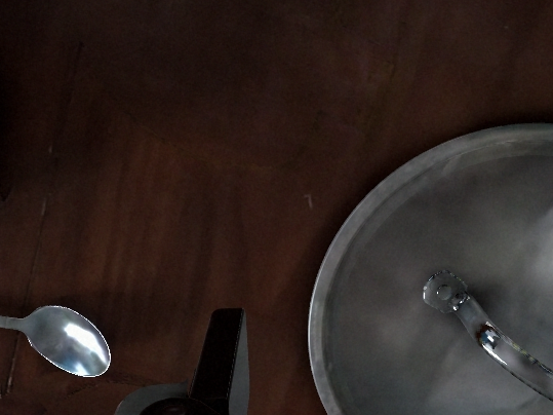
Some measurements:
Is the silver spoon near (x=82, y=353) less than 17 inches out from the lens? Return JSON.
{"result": true}
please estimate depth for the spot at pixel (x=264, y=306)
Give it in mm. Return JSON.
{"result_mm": 346}
